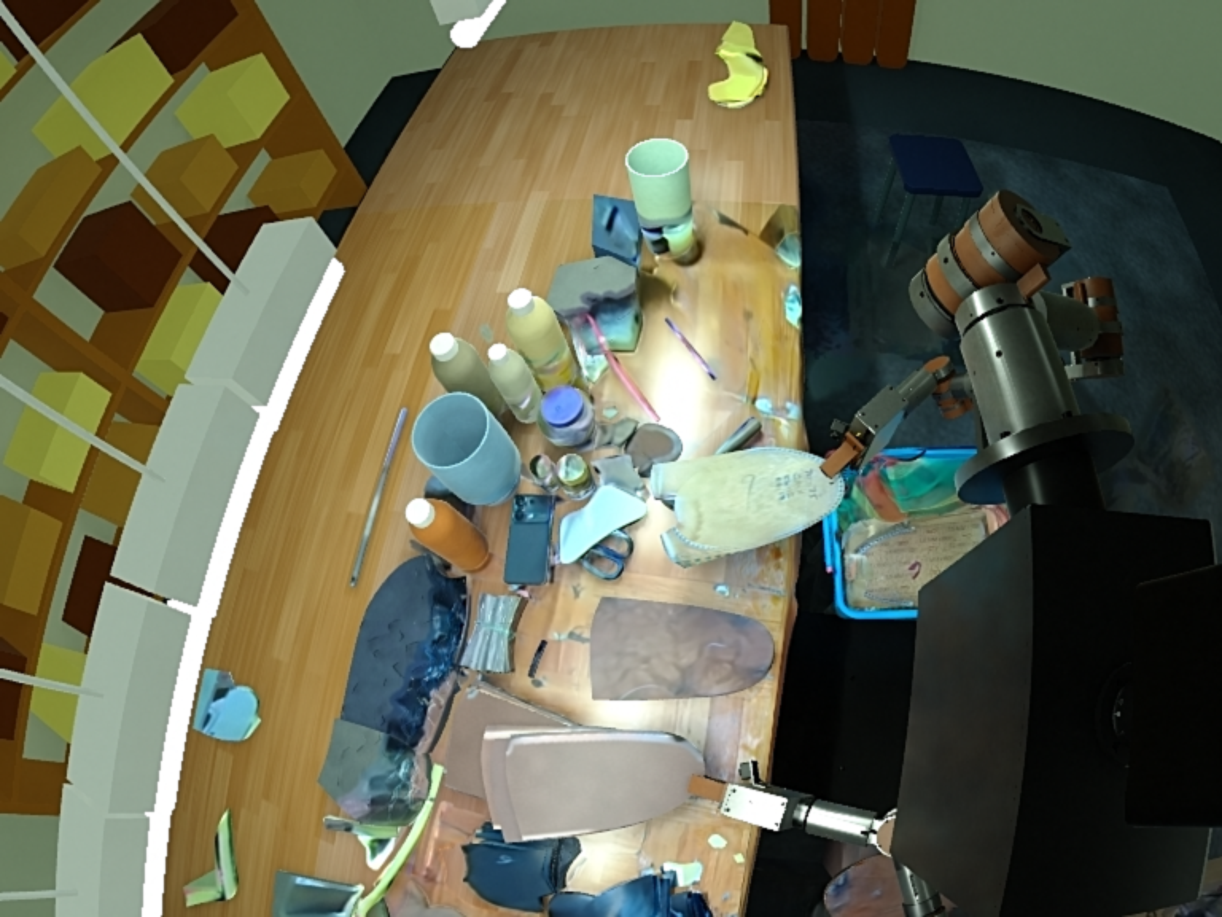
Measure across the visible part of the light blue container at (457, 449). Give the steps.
True size ≈ 12.9 cm
Edges: (440, 480), (499, 421)
Size in the image = sqrt((499 - 440)^2 + (480 - 421)^2) = 83 px
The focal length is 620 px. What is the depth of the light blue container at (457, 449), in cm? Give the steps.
Distance = focal length * true size / size in the image = 620 * 12.9 / 83 = 96.4 cm
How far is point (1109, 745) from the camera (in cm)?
27.4
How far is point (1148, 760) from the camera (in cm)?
16.1
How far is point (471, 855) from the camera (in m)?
0.82
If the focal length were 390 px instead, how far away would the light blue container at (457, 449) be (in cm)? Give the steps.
Distance = focal length * true size / size in the image = 390 * 12.9 / 83 = 60.6 cm
